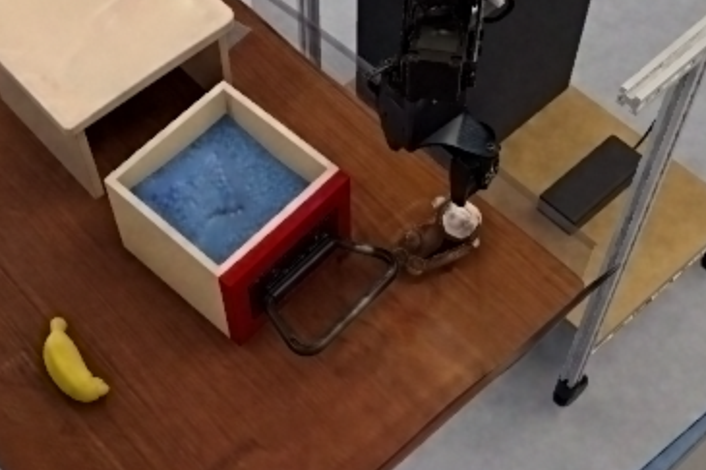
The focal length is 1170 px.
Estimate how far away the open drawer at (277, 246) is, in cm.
80.4
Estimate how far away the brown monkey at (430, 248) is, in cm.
84.3
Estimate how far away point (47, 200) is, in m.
0.893
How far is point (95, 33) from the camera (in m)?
0.835
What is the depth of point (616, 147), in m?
1.492
